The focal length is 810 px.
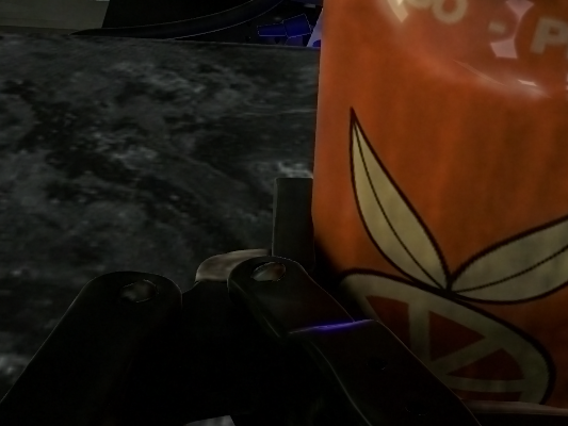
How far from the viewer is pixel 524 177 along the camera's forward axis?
0.10 metres

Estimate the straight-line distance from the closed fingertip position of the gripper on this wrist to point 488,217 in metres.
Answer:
0.07

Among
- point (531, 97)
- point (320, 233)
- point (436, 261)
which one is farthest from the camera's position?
point (320, 233)

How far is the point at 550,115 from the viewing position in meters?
0.09

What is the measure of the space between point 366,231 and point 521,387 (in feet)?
0.12

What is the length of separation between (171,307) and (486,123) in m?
0.05

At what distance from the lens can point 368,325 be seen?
0.338 ft

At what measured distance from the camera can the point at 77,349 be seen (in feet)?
0.34

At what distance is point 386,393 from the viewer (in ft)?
0.29

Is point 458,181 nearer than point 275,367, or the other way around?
point 458,181

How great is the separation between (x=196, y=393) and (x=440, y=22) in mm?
66

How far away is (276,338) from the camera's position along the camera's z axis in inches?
4.19

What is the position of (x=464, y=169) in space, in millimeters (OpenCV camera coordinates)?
(22, -5, 100)

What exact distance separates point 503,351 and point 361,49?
2.03 inches

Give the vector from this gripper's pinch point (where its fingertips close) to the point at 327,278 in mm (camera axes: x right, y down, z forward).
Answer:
(-31, 10, -31)

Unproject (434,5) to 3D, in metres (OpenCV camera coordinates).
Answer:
(0.017, -0.024, 0.093)

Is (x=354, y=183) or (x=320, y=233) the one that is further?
(x=320, y=233)

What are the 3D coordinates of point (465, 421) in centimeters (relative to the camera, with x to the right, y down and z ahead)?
(2.0, 2.3, 8.7)

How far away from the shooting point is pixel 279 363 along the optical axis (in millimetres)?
106

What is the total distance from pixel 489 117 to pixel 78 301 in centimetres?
6.1

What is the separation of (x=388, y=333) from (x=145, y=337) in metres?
0.03

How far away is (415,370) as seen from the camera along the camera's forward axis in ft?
0.31

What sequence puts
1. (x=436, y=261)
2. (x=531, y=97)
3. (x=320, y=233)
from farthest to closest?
(x=320, y=233) → (x=436, y=261) → (x=531, y=97)

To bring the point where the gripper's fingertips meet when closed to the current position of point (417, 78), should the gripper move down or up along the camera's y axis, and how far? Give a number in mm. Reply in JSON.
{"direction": "up", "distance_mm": 17}

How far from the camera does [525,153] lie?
95 mm
